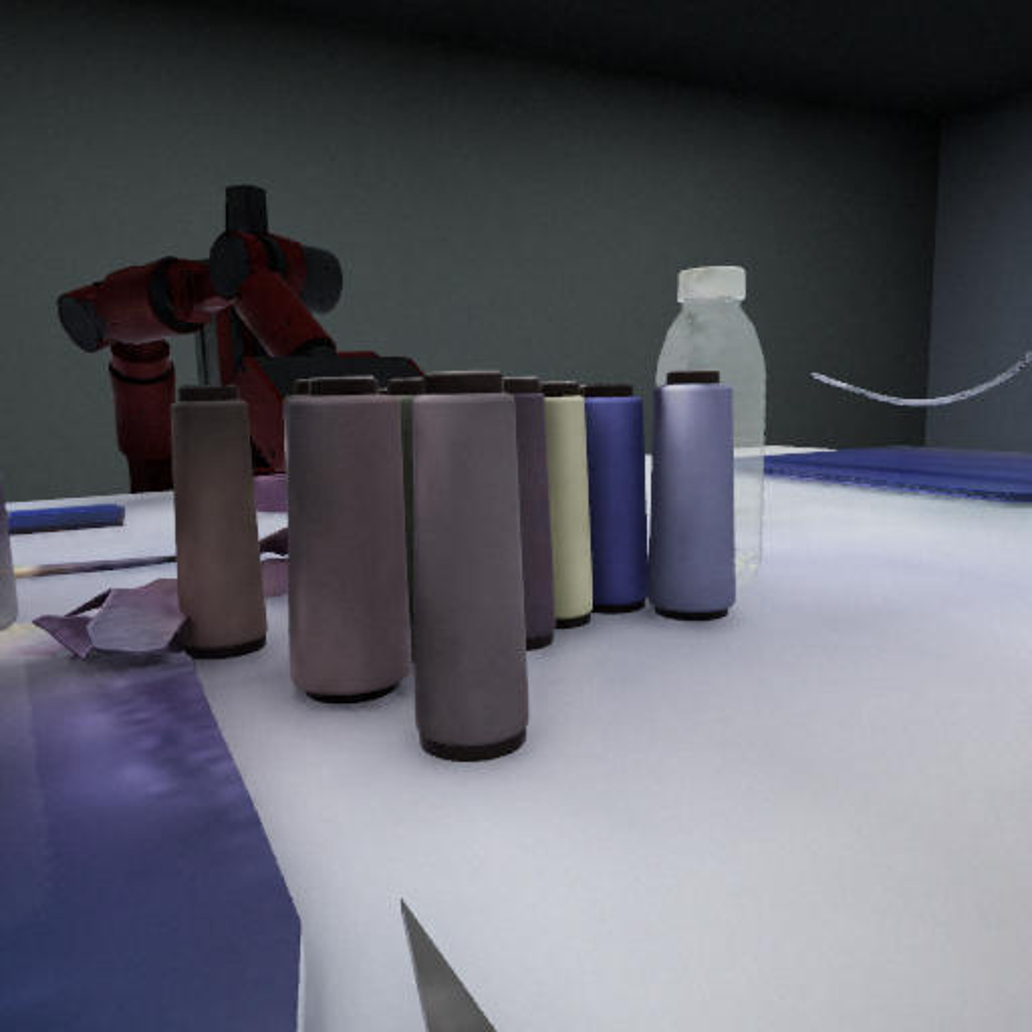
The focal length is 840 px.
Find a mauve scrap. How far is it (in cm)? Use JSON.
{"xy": [162, 619], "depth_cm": 37.4}
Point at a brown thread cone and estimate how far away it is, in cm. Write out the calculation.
Position in the image: (212, 472)
Opposite edges: (208, 385), (225, 658)
Size in the image = √((225 − 208)² + (658 − 385)²) = 274 px
True size ≈ 12.6 cm
Distance = focal length × true size / size in the image = 840 × 12.6 / 274 = 38.6 cm
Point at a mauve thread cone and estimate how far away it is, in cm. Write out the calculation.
Position in the image: (341, 658)
Opposite edges: (349, 377), (349, 703)
Size in the image = 703 − 377 = 326 px
True size ≈ 12.6 cm
Distance = focal length × true size / size in the image = 840 × 12.6 / 326 = 32.5 cm
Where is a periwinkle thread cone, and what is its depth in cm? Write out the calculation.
Position in the image: (690, 476)
Opposite edges: (691, 369), (691, 620)
Size in the image = 620 − 369 = 251 px
True size ≈ 12.7 cm
Distance = focal length × true size / size in the image = 840 × 12.7 / 251 = 42.5 cm
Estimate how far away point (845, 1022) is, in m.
0.164
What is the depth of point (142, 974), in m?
0.161
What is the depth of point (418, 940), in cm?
14.6
